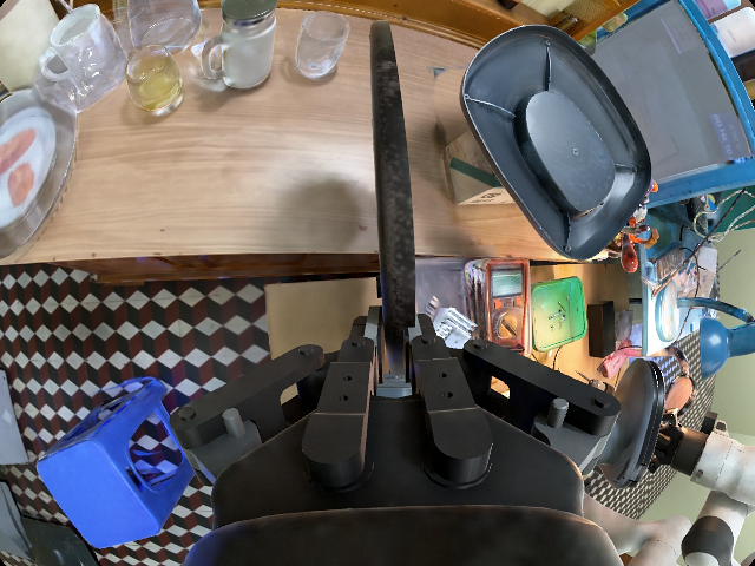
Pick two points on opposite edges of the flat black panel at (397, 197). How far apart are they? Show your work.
Physical size ≈ 1.3 cm
Edge pixels: (376, 198), (411, 197)
Size in the image = √((411 − 376)² + (198 − 197)²) = 35 px
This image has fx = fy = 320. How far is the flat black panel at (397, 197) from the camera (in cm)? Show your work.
Distance from the camera = focal length × physical size / size in the image = 320 × 1.3 / 35 = 11.9 cm
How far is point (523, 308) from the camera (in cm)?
45.6
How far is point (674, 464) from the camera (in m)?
0.301
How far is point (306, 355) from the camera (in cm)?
10.8
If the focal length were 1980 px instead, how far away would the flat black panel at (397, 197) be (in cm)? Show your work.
Distance from the camera = focal length × physical size / size in the image = 1980 × 1.3 / 35 = 73.5 cm
